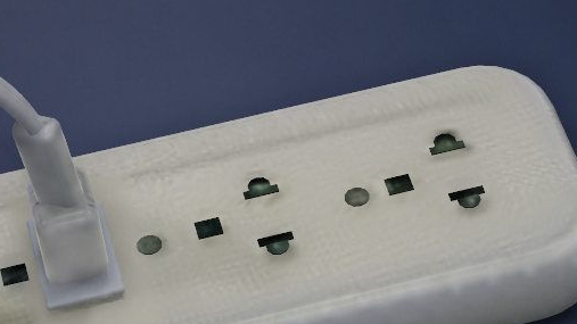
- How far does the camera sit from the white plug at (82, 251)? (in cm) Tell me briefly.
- 55.1 cm, roughly.
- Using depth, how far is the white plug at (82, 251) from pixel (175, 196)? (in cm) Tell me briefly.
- The distance is about 3.1 cm.
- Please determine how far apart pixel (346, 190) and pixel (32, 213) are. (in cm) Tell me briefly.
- Roughly 6.6 cm.
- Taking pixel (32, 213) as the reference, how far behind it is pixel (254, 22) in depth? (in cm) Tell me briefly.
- 8.8 cm farther.
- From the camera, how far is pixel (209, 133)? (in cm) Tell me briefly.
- Maybe 58.6 cm.
